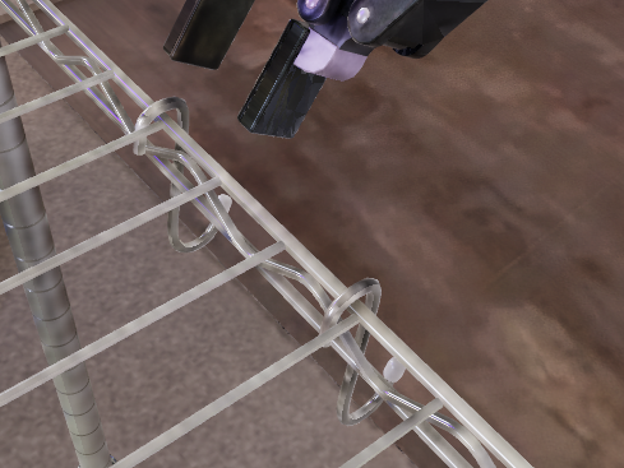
> Which one's nearer, the point at (602,47) or the metal hook at (175,101)? Format: JSON
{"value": "metal hook at (175,101)"}
> The point at (130,295) or the point at (370,114), which one's closer? Format: JSON
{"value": "point at (130,295)"}
> is the point at (9,177) behind the point at (471,186) depth-wise
Format: JSON
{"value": false}
